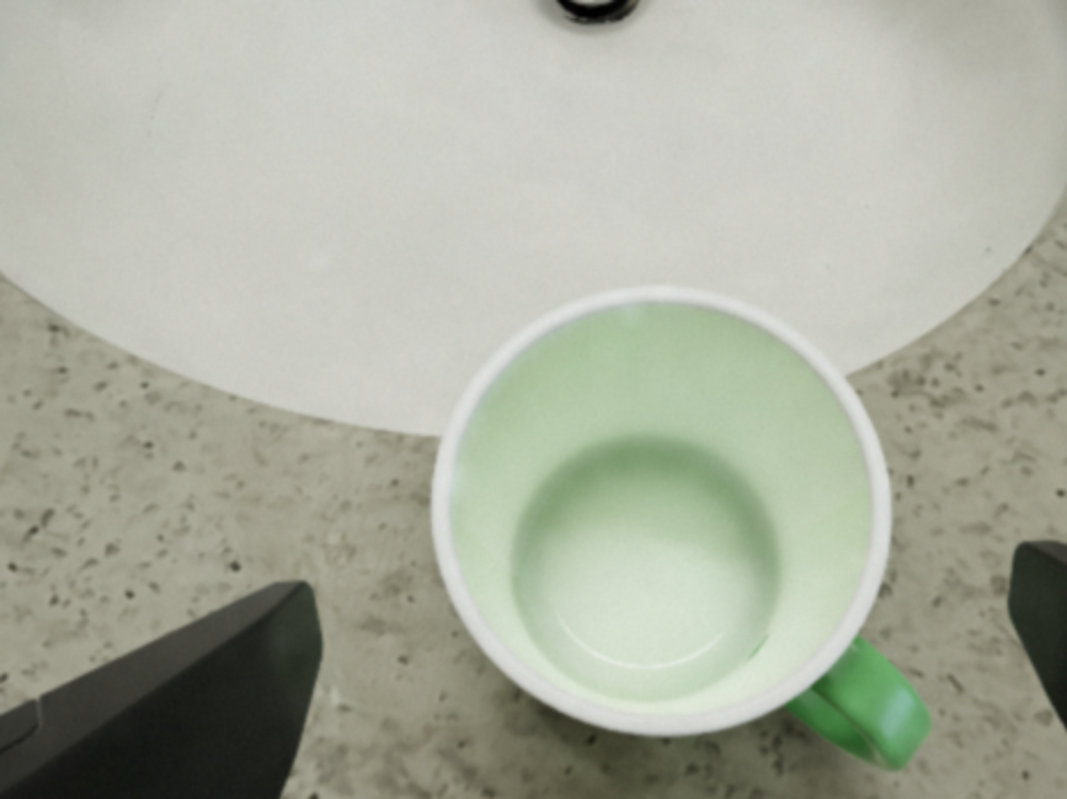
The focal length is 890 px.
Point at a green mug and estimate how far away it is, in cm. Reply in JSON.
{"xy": [702, 496], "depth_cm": 22.8}
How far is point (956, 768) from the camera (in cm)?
21.7
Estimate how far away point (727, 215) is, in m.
0.394
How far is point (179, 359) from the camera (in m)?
0.324
